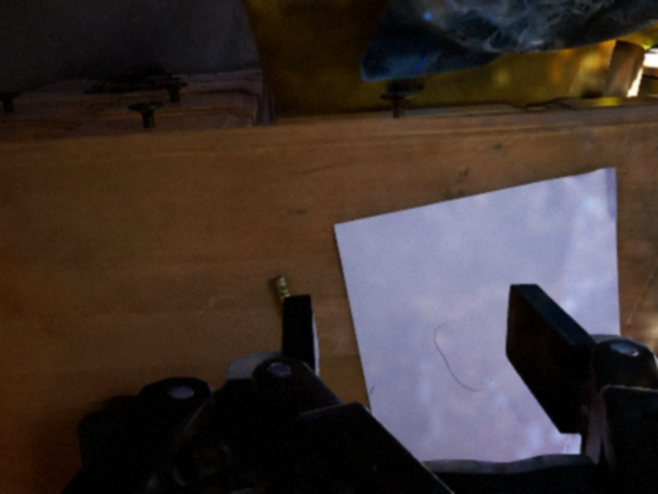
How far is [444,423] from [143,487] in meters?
0.50

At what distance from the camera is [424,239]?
0.49 meters

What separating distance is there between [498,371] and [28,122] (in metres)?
0.51

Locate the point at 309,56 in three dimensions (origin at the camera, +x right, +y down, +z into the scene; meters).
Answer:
(-0.022, -0.208, 0.698)

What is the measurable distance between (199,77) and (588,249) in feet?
2.30

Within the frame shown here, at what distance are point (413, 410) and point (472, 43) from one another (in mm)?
307

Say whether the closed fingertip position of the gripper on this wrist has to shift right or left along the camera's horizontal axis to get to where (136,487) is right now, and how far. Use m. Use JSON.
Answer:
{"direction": "left", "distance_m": 0.049}

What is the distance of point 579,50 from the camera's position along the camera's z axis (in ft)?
2.36

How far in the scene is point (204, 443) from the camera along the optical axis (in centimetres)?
11.4

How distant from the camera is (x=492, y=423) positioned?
561 mm

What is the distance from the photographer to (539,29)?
0.50 m

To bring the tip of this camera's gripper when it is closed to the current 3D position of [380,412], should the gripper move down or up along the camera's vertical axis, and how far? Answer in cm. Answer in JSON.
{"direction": "down", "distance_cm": 12.2}

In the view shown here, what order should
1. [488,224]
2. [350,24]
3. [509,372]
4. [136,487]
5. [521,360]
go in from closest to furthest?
[136,487] → [521,360] → [488,224] → [509,372] → [350,24]

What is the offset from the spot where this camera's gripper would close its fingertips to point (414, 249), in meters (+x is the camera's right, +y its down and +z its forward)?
(0.045, -0.018, 0.323)

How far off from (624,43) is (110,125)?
24.27 inches

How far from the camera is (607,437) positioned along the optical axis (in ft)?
0.32

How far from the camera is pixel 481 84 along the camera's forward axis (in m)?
0.71

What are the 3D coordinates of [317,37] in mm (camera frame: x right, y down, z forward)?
(-13, -226, 690)

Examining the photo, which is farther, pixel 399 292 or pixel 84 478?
pixel 399 292

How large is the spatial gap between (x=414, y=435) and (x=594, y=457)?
1.534ft

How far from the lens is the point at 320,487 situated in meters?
0.10

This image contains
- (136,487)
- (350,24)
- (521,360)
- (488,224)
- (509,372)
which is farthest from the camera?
(350,24)

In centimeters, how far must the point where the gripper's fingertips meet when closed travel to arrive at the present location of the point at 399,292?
33.8

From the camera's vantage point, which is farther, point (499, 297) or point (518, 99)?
point (518, 99)

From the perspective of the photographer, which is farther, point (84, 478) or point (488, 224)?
point (488, 224)

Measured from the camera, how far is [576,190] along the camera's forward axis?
0.49 metres

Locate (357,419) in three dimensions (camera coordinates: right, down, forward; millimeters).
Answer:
(4, 27, 99)
